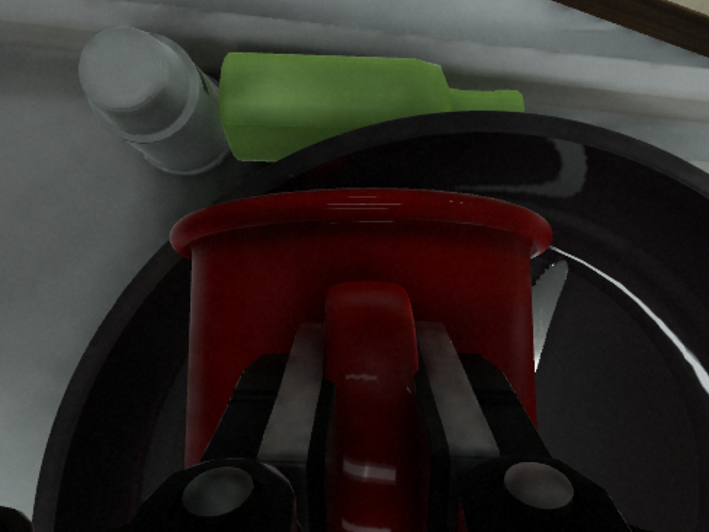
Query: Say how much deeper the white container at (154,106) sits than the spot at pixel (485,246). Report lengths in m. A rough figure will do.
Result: 0.07
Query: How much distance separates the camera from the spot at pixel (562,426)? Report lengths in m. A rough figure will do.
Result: 0.24
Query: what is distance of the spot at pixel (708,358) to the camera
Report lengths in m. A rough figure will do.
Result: 0.23
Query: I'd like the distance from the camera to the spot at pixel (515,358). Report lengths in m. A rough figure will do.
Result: 0.10
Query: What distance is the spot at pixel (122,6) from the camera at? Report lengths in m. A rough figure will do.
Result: 0.21
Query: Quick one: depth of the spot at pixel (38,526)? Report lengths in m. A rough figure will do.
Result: 0.18
